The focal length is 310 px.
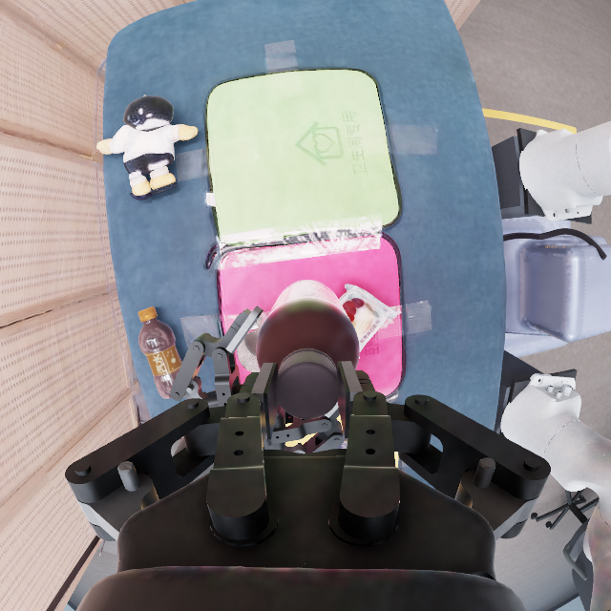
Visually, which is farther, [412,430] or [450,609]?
[412,430]

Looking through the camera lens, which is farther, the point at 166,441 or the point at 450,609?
the point at 166,441

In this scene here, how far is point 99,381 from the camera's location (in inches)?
39.41

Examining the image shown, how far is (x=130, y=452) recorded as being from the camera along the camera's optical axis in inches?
2.86

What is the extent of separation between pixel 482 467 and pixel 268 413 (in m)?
0.081

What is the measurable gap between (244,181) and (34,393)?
0.847 m

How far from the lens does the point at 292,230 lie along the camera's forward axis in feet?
1.559

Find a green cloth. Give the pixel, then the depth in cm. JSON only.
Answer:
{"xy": [281, 146], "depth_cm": 45.1}

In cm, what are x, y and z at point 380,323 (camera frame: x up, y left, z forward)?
(-2.8, -11.8, 48.0)

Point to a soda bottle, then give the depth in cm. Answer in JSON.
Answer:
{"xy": [167, 363], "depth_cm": 46.6}

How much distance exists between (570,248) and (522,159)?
20.7 centimetres

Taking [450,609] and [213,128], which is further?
[213,128]

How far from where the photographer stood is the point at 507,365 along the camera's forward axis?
63.9 centimetres

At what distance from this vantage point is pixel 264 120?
0.442 meters

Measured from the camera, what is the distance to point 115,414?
1.099 m

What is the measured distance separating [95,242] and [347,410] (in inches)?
45.52

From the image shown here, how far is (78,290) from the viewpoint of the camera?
85.3 cm

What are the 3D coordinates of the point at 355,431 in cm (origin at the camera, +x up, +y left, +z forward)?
(-3.4, -1.4, 8.0)

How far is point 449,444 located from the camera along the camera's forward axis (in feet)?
0.268
